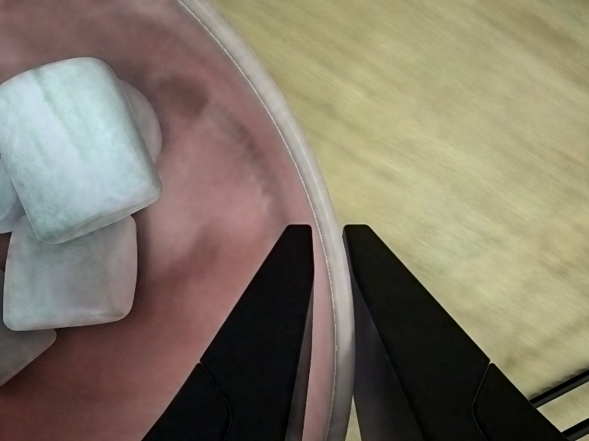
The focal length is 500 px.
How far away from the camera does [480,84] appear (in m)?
0.197

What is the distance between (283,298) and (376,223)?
14.4 centimetres

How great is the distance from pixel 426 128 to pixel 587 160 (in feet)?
0.218

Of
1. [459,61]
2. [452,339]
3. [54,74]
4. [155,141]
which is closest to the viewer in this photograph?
[452,339]

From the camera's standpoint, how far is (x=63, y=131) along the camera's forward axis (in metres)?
0.089

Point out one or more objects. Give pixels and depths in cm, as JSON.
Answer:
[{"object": "marshmallow", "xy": [81, 123], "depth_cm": 9.0}, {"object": "black wire basket", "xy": [549, 394], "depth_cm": 20.5}]

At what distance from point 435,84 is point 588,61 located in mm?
61

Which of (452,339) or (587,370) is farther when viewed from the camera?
(587,370)

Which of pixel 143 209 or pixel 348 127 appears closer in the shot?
pixel 143 209

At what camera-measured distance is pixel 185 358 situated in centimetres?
15.0

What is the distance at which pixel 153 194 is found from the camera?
0.102 meters

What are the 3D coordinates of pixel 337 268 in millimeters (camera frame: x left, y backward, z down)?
(-5, -63, 6)

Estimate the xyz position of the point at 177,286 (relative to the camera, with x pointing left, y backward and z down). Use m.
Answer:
(0.035, -0.147, 0.020)

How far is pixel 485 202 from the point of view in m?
0.201

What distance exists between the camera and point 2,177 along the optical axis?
0.116 meters

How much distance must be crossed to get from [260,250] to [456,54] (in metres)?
0.116

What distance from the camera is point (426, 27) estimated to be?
19.5cm

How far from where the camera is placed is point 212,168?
143 millimetres
